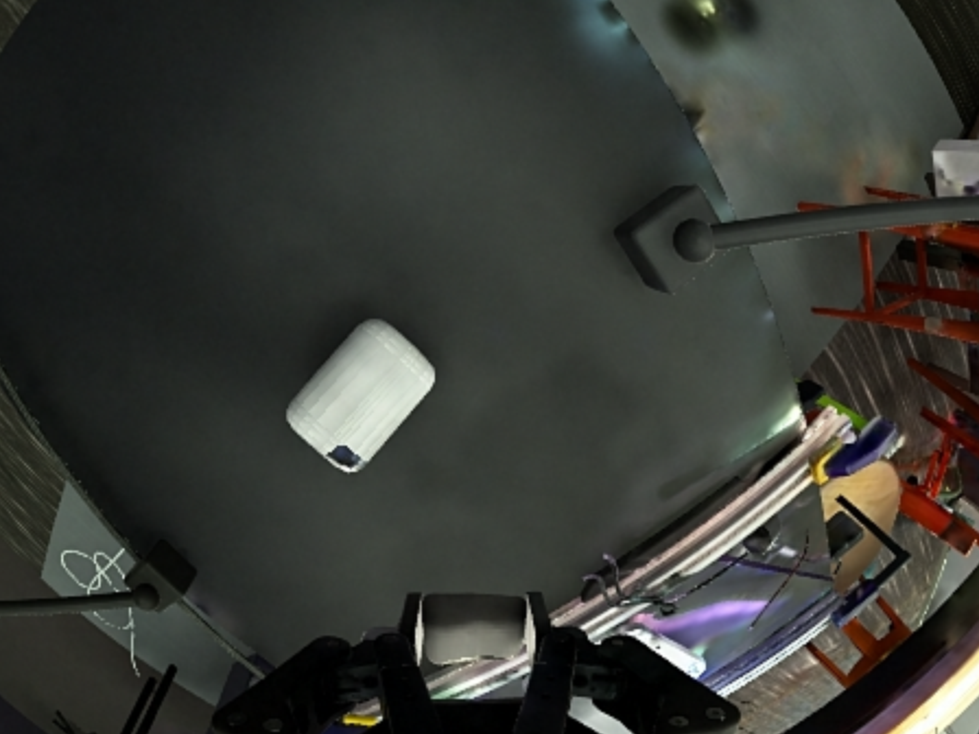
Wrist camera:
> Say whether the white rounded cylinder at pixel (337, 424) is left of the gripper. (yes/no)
yes
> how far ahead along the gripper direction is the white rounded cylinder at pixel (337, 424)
approximately 5.8 cm
